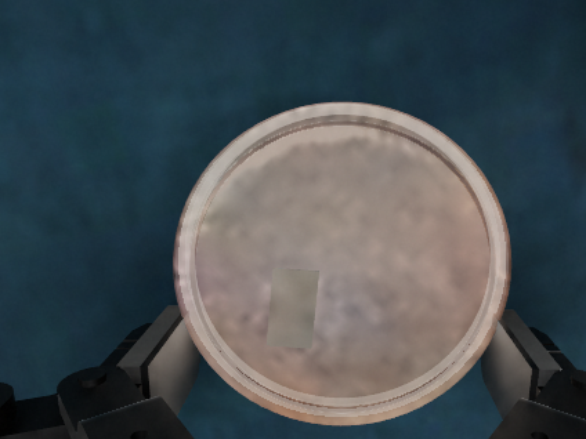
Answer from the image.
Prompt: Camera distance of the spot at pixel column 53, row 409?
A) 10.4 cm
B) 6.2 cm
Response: A)

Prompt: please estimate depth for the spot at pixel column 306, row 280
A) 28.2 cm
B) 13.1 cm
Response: B)

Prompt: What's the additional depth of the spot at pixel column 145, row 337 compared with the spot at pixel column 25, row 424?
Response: 2.5 cm.

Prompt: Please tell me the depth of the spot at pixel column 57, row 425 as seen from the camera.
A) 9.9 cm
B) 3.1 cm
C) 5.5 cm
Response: A)

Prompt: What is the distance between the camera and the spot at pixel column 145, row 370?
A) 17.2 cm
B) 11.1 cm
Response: B)

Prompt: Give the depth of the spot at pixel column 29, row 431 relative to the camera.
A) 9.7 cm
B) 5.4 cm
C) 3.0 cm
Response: A)

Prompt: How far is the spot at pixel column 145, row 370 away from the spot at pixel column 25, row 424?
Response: 2.2 cm.

